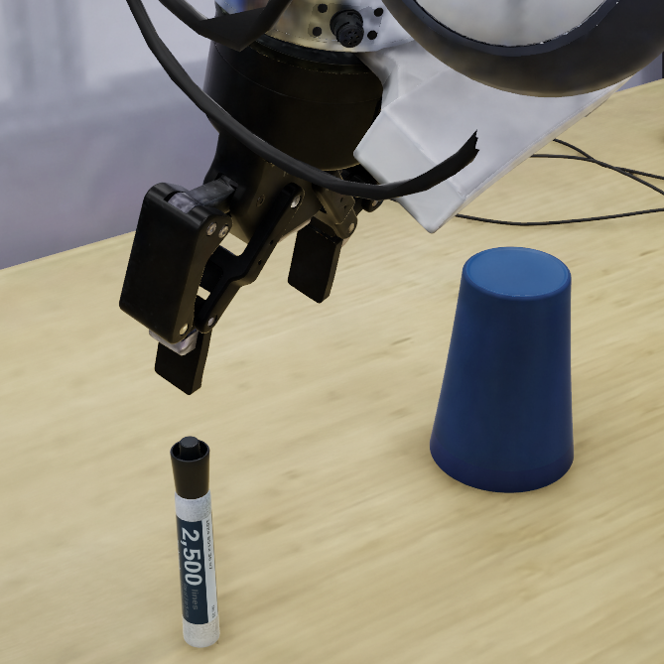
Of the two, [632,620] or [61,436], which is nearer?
[632,620]

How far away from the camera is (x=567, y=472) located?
822 millimetres

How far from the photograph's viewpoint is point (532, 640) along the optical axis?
2.313ft

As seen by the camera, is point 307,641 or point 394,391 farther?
point 394,391

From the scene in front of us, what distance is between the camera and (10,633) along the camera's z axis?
70.6 cm

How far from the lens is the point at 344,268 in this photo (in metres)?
1.03

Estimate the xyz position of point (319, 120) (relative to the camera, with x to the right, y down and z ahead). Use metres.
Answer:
(-0.005, -0.077, 0.511)

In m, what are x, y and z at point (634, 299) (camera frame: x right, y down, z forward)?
(0.213, -0.023, 0.993)

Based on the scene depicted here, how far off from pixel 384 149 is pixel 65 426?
0.45 metres

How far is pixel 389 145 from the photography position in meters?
0.46

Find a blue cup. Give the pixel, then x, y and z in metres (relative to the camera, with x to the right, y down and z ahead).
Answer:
(501, 440), at (0.095, 0.061, 0.790)

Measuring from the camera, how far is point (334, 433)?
0.85 m

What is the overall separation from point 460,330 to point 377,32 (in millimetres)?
320

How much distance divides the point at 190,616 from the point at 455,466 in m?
0.20

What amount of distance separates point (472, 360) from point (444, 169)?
0.41 metres

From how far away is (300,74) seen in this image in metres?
0.50

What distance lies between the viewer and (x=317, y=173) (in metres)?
0.41

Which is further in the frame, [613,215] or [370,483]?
[613,215]
